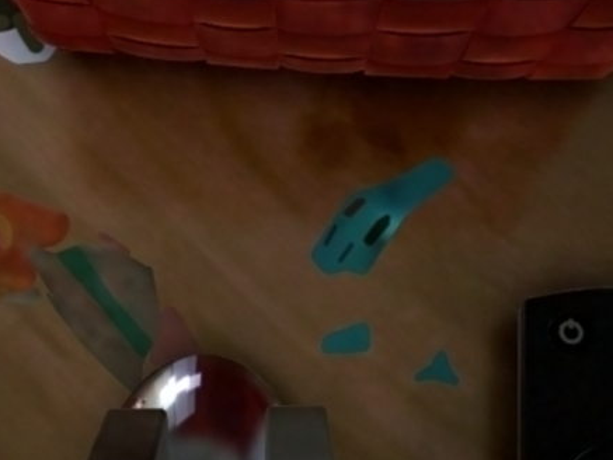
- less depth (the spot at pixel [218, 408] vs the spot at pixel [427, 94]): the spot at pixel [218, 408]
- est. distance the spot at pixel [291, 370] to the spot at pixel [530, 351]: 4.2 cm
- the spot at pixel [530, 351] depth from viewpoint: 16.3 cm
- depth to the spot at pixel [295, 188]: 18.2 cm
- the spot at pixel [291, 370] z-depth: 17.3 cm
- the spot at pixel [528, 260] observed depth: 18.1 cm
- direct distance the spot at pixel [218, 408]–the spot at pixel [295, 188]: 4.5 cm
